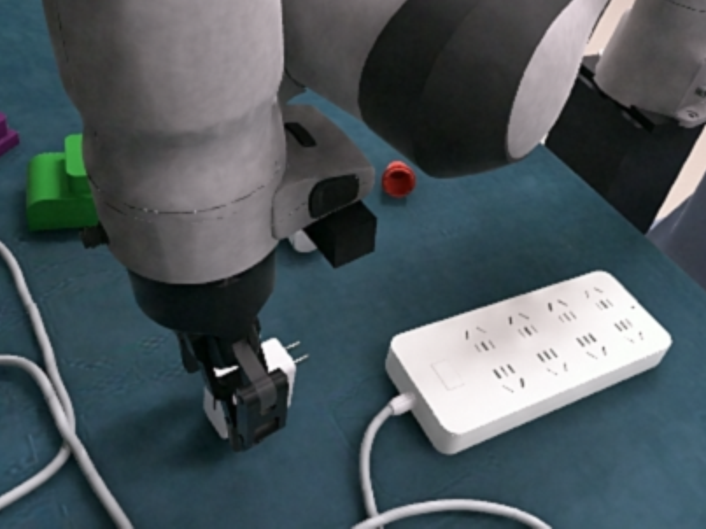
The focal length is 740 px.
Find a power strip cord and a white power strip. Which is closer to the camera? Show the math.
Power strip cord: pixel (27, 486), depth ≈ 43.6 cm
White power strip: pixel (549, 347), depth ≈ 57.7 cm
Comparison: 43.6 < 57.7
Closer to the camera: power strip cord
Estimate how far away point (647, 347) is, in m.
0.599
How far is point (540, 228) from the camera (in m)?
0.739
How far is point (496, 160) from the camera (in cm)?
30.3
